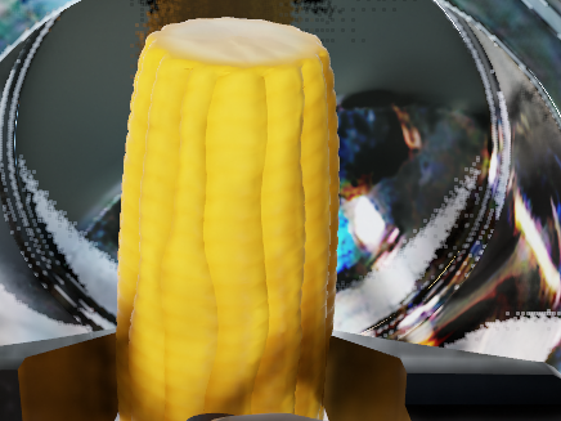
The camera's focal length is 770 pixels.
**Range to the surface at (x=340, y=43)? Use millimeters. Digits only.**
297

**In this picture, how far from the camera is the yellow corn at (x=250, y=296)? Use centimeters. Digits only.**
15.6

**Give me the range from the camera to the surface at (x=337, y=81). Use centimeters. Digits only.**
30.6

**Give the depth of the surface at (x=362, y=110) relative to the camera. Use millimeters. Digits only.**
312

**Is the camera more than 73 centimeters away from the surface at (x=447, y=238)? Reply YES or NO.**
NO.

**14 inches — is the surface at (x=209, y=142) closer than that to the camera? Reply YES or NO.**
YES.

